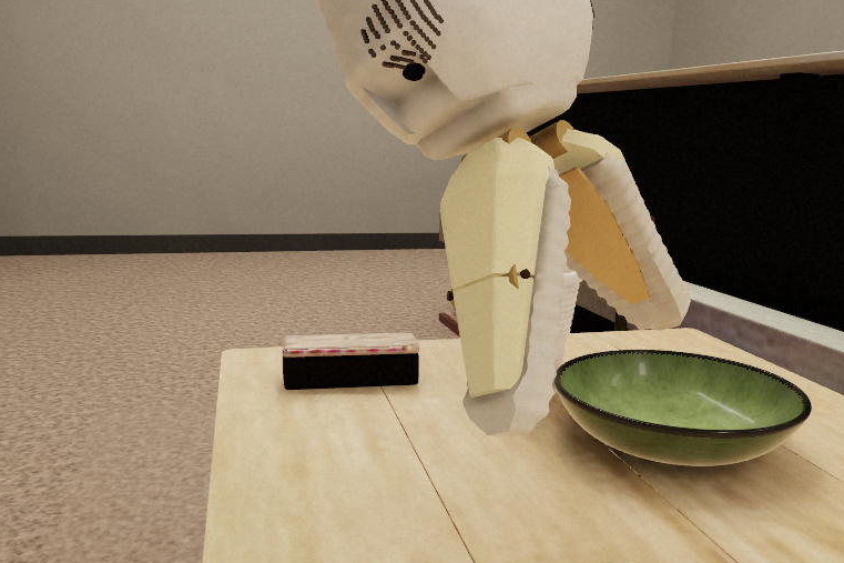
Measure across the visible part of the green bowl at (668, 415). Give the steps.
Real span ≈ 18.1 cm
Edge pixels: (557, 393), (802, 423)
Span in the image = √((802 − 557)² + (423 − 393)²) = 247 px
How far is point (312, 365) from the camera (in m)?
0.704
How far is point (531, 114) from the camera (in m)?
0.263
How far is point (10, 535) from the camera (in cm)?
127.1
